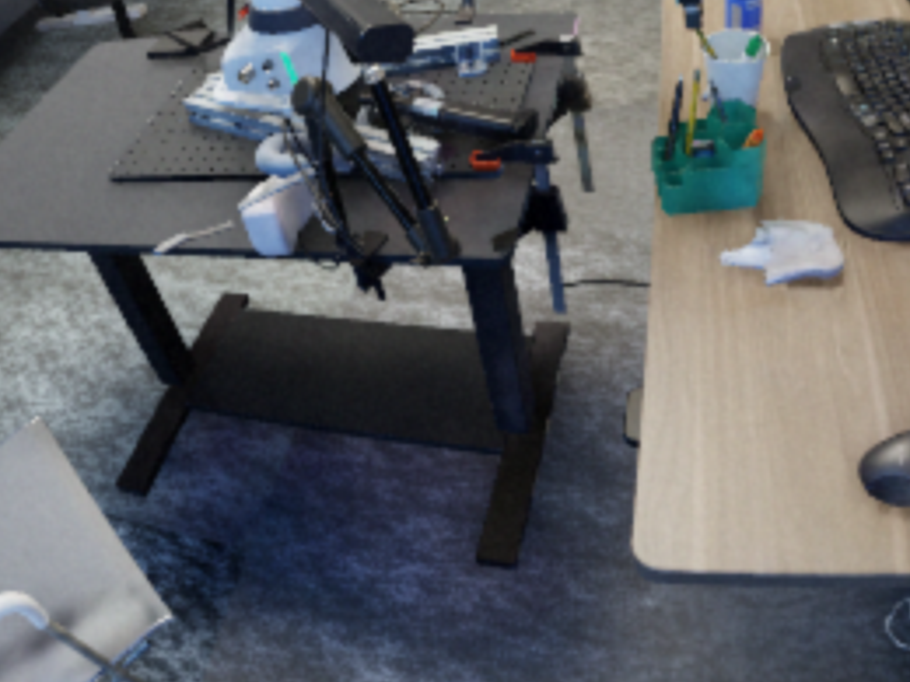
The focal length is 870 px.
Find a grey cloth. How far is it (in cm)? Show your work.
Location: (824, 257)
Endpoints: (721, 253), (842, 253)
Size in pixels = 842 - 721 = 121 px
Actual size ≈ 13.5 cm
Depth = focal length * actual size / size in pixels = 870 * 13.5 / 121 = 97.1 cm
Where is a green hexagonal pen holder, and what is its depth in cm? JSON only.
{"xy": [691, 176], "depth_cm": 97.6}
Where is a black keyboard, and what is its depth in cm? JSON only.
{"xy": [873, 134], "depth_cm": 103.4}
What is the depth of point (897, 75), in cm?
111.2
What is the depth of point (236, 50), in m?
1.148
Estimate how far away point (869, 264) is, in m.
0.921
